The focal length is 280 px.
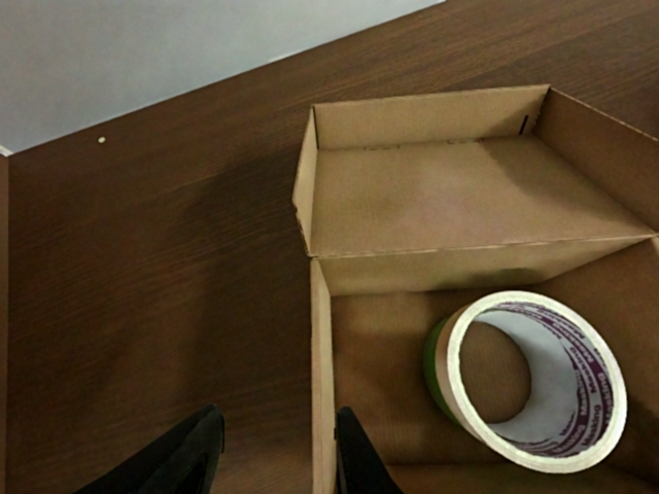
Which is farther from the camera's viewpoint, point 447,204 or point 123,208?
point 123,208

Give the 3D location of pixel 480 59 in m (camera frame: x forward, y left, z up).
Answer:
(0.353, -0.191, 0.238)

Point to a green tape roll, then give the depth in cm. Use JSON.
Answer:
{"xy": [545, 401], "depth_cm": 19.4}

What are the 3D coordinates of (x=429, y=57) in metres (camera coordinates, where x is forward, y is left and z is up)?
(0.361, -0.130, 0.246)

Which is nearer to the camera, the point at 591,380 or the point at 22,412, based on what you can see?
the point at 591,380

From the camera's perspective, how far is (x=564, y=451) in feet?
0.472

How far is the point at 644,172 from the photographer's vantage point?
0.159 metres

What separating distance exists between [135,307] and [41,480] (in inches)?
5.49

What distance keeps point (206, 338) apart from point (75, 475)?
5.30 inches

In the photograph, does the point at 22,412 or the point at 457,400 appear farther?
the point at 22,412

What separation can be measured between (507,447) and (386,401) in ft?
0.299

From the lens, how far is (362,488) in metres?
0.048

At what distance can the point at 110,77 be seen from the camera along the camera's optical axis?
12.78 inches

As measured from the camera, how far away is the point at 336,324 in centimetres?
24.3

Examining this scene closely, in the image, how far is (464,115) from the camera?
0.236m

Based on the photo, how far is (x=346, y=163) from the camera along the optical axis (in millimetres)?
236

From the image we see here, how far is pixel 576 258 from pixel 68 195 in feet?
1.599

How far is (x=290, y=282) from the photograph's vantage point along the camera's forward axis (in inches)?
10.32
